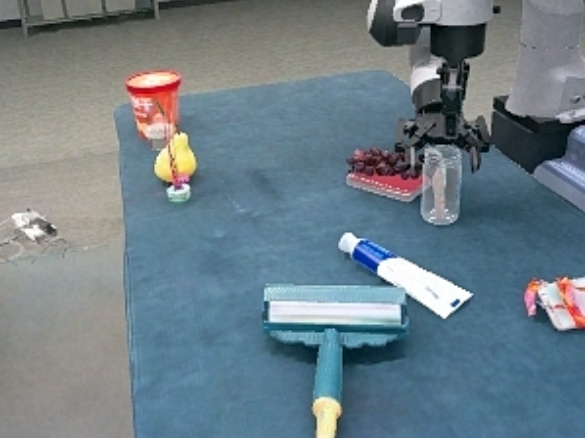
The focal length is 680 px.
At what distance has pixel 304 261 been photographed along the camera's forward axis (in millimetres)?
1012

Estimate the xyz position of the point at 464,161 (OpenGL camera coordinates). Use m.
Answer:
(0.318, 0.109, -1.294)

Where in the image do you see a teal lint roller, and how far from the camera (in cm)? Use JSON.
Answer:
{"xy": [335, 321], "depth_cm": 82.9}

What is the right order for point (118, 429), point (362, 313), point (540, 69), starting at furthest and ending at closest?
point (118, 429) > point (540, 69) > point (362, 313)

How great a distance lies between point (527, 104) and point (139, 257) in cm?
85.9

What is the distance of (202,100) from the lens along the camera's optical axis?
5.528ft

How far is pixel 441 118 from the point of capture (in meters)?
1.129

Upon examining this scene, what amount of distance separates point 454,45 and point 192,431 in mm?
604

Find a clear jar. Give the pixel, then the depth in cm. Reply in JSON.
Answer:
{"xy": [443, 208], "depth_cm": 106.8}

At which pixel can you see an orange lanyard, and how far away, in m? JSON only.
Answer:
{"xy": [560, 300], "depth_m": 0.869}

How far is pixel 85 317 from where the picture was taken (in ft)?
7.058

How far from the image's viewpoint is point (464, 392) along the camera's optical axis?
2.525 feet

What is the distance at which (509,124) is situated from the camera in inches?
57.74

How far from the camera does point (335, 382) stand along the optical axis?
742 millimetres

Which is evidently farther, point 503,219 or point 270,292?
point 503,219

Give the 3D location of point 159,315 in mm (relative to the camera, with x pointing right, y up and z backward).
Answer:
(-180, -130, -905)

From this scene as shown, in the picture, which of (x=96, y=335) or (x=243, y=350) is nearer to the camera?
(x=243, y=350)

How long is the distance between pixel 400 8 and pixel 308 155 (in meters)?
0.463

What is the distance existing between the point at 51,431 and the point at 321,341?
1.205 m

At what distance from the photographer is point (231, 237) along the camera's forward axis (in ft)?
3.543
